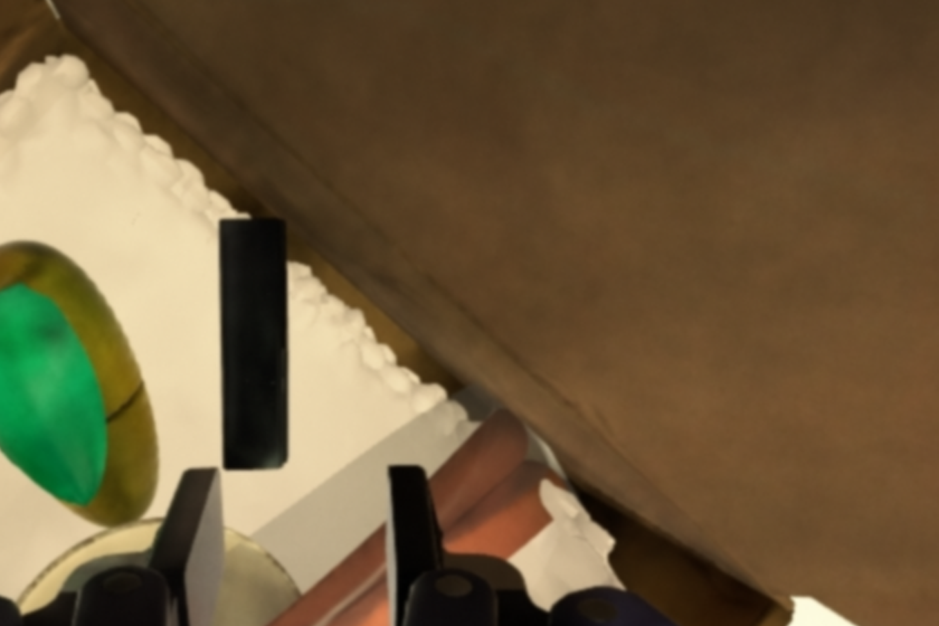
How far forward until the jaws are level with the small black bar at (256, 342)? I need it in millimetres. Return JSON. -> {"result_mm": 80}
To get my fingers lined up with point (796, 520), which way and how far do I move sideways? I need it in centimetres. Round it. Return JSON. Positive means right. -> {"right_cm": 10}
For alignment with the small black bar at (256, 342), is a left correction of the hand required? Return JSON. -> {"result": true}
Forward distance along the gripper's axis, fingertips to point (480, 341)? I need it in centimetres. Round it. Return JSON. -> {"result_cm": 4}
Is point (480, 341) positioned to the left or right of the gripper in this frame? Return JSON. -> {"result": "right"}
